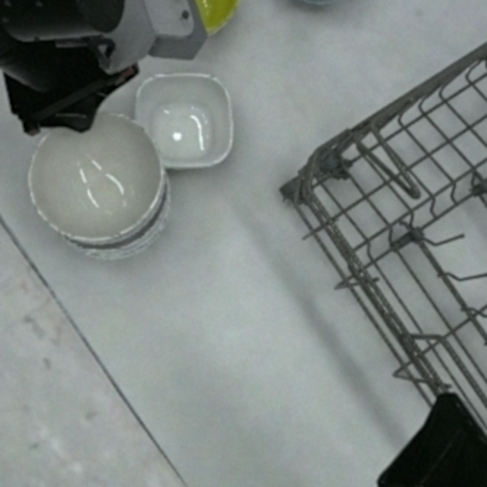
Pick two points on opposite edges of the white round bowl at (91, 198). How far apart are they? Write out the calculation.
True size ≈ 11.9 cm
Edge pixels: (34, 205), (161, 155)
Apparent size = √((161 - 34)² + (205 - 155)²) = 136 px
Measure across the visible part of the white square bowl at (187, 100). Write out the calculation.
True size ≈ 10.3 cm
Edge pixels: (184, 73), (184, 168)
Apparent size = 168 - 73 = 95 px
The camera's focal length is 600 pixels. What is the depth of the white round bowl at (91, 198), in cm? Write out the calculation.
Distance from the camera = focal length × true size / apparent size = 600 × 11.9 / 136 = 52.5 cm
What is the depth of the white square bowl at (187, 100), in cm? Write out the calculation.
Distance from the camera = focal length × true size / apparent size = 600 × 10.3 / 95 = 65.1 cm
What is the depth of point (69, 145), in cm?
56.1
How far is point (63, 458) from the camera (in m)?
0.609
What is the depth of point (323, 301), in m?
0.666
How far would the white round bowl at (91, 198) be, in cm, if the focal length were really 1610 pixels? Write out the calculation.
Distance from the camera = focal length × true size / apparent size = 1610 × 11.9 / 136 = 140.9 cm
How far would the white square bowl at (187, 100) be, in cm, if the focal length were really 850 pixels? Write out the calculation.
Distance from the camera = focal length × true size / apparent size = 850 × 10.3 / 95 = 92.2 cm
